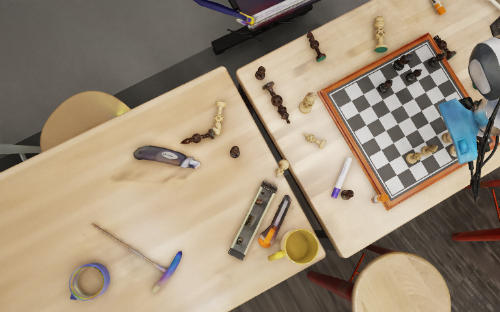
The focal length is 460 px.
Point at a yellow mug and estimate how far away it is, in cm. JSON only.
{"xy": [305, 240], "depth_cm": 122.5}
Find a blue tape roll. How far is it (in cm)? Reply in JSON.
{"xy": [74, 277], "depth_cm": 113.6}
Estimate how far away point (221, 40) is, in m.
2.241
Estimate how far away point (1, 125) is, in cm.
219.6
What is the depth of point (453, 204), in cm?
228.4
